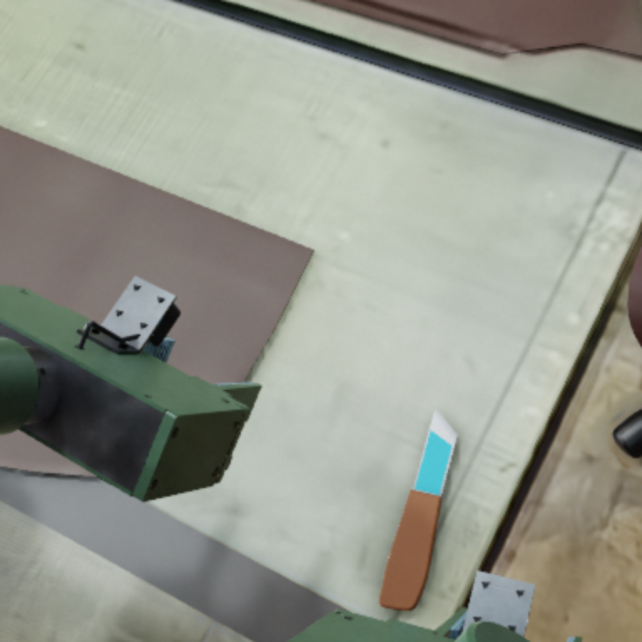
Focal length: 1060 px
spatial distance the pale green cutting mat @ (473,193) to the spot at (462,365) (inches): 5.6
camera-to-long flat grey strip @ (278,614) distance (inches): 28.9
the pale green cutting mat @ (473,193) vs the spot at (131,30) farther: spot at (131,30)
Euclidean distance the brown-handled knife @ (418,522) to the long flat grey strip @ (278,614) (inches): 4.6
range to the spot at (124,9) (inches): 38.5
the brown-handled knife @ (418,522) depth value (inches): 28.7
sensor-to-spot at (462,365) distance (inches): 30.5
